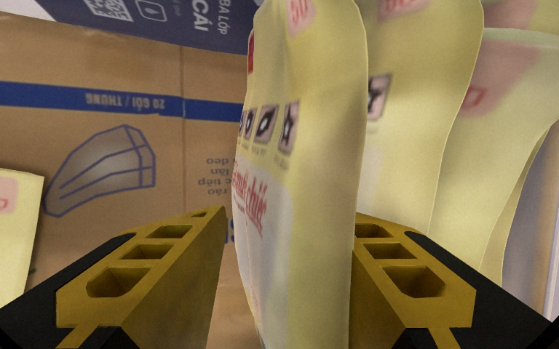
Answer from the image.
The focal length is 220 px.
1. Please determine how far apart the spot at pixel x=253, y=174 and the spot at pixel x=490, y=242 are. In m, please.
roughly 0.106 meters
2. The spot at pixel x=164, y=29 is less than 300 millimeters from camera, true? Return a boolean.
true
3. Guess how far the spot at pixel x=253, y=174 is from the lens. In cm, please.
roughly 10.2 centimeters
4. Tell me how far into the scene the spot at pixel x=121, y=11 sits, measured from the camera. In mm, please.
roughly 140 millimeters
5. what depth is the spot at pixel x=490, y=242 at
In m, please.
roughly 0.092 meters
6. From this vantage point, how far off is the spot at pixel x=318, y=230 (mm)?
roughly 63 millimeters
